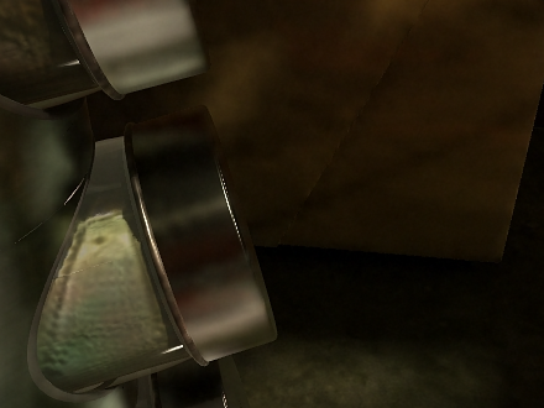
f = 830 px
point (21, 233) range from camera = 0.115 m
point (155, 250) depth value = 0.126 m
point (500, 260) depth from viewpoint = 0.320 m
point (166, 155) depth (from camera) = 0.131 m
